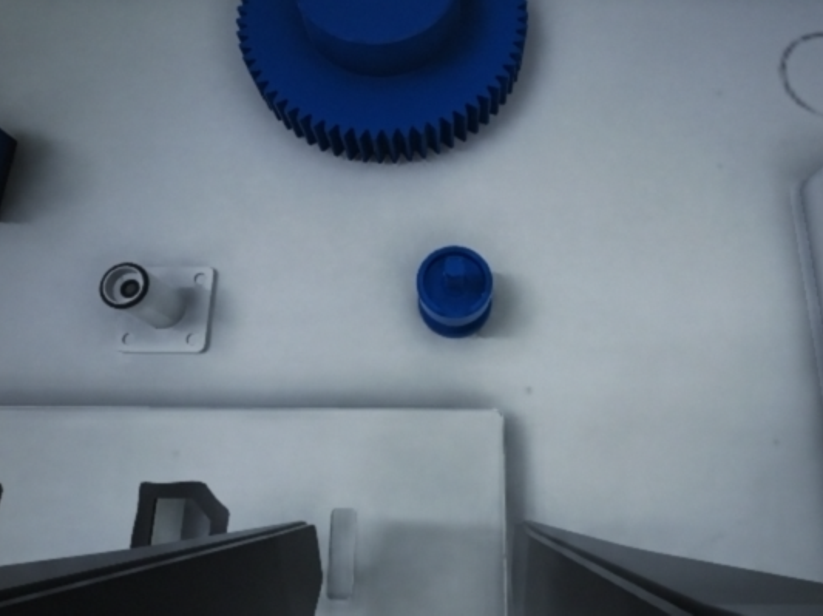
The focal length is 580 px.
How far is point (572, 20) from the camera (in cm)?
13.6
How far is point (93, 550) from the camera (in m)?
0.097
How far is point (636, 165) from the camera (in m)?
0.126
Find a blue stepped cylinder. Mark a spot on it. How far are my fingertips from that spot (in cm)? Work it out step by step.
Where the fingertips would meet: at (415, 548), depth ≈ 8.5 cm
Blue stepped cylinder: at (442, 303), depth ≈ 10.4 cm
Forward = object depth - fingertip depth = 10.4 - 8.5 = 1.9 cm
Right of the fingertips ≈ 0.3 cm
Down from the fingertips ≈ -3.6 cm
Distance = sqrt(forward^2 + right^2 + down^2) = sqrt(1.9^2 + 0.3^2 + (-3.6)^2) = 4.1 cm
